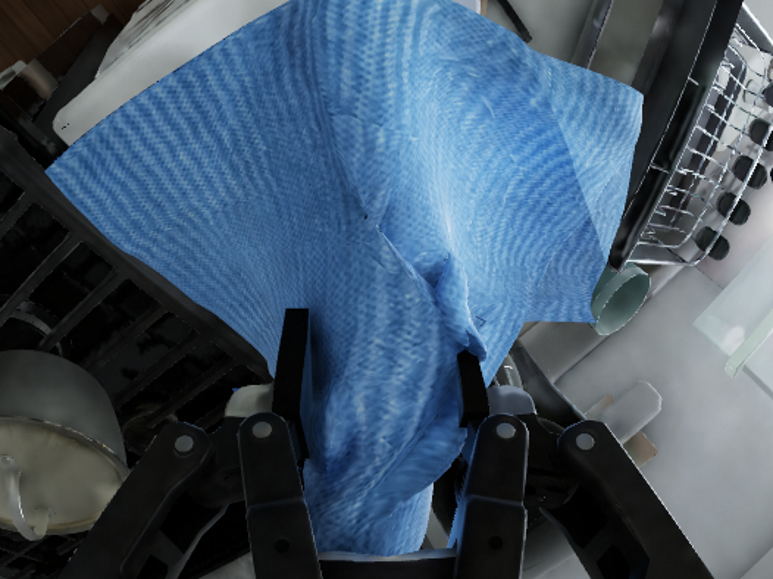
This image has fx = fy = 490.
From this vantage point, how far off is the dish rack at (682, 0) (millimetres)?
=> 315 millimeters
Need depth of the metal cookware at (60, 481) from the camera. I need it in millimetres.
=> 330 millimeters
Give the distance from the end effector fingertips to the pot at (71, 406). I need it in millimetres.
=> 318 millimeters
how far left or right do the fingers have to go to be in line with the dish rack
I need it in millimetres.
=> right 265 millimeters
